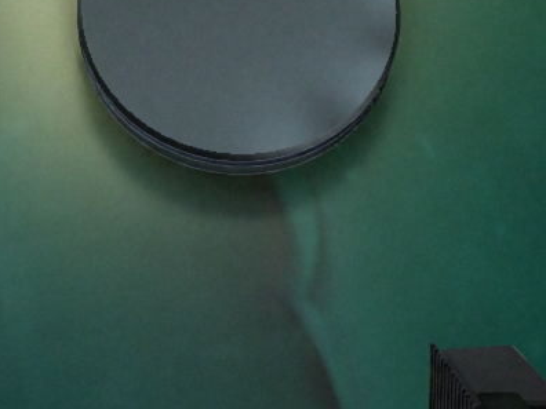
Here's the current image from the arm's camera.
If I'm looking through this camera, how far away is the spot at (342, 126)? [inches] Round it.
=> ~9 in
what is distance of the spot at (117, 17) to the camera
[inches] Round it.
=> ~9 in
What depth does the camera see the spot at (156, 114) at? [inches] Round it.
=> ~9 in
